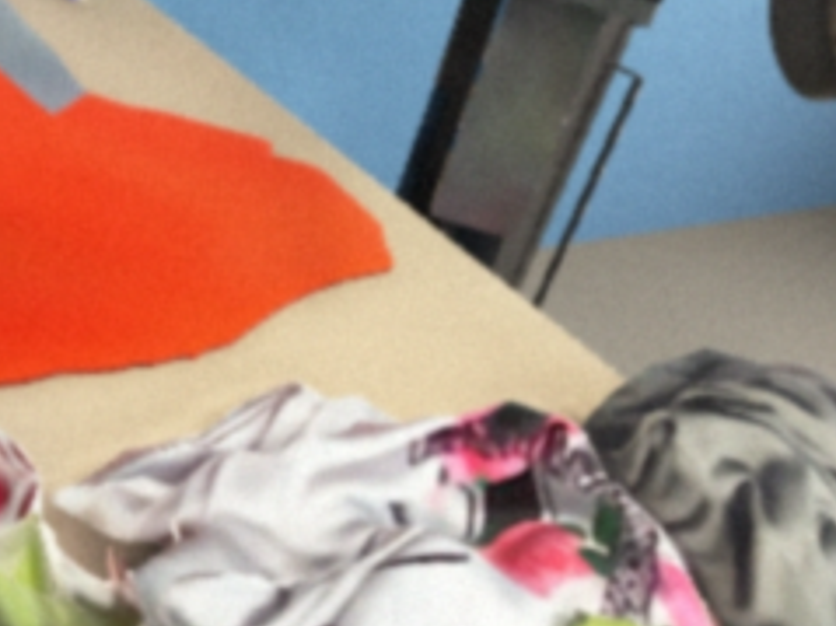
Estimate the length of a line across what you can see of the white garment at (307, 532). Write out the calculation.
Real size ≈ 19.4 cm
Edge pixels: (77, 484), (709, 618)
Size in the image = √((709 − 77)² + (618 − 484)²) = 646 px
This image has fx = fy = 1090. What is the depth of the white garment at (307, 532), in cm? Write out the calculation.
Depth = focal length × real size ÷ size in the image = 1090 × 19.4 ÷ 646 = 32.7 cm
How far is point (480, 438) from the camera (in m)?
0.359
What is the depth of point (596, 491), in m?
0.345
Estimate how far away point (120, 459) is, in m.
0.349
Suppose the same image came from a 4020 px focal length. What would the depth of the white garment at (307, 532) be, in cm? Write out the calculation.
Depth = focal length × real size ÷ size in the image = 4020 × 19.4 ÷ 646 = 120.7 cm
